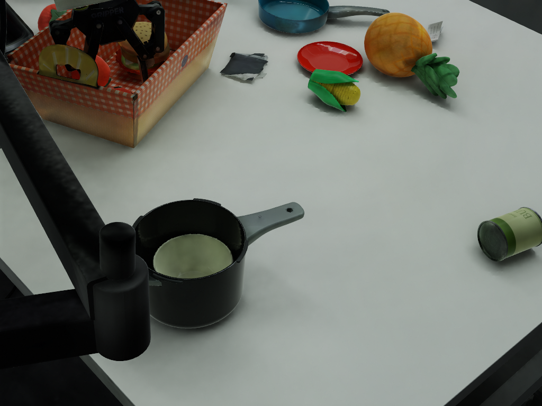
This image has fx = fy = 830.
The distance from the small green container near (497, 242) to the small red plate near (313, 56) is 46 centimetres.
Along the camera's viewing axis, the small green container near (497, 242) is 92 centimetres out.
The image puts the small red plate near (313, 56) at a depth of 125 centimetres.
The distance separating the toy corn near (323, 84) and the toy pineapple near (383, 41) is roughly 12 centimetres.
